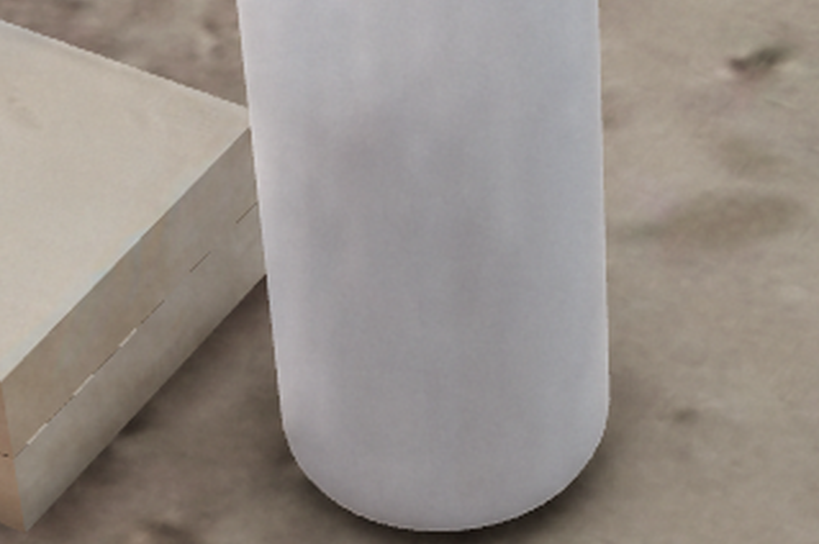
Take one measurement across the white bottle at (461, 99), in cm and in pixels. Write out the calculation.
True size ≈ 5.4 cm
Edge pixels: (249, 117), (600, 88)
Apparent size = √((600 - 249)² + (117 - 88)²) = 352 px
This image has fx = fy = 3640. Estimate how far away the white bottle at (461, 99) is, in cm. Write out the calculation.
Distance = focal length × true size / apparent size = 3640 × 5.4 / 352 = 55.8 cm
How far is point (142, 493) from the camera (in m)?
0.61
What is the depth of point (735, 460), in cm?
60.9
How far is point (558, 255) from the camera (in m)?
0.56
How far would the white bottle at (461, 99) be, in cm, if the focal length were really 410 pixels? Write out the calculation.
Distance = focal length × true size / apparent size = 410 × 5.4 / 352 = 6.3 cm
